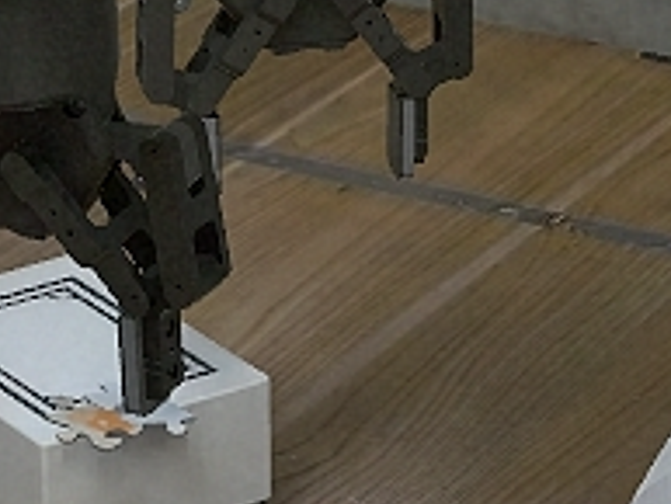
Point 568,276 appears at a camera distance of 2.39 meters.
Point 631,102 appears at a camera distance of 2.59 meters.
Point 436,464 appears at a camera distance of 2.20 meters.
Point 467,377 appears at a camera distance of 2.28 meters.
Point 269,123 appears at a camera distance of 2.56 meters.
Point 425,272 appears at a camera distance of 2.39 meters.
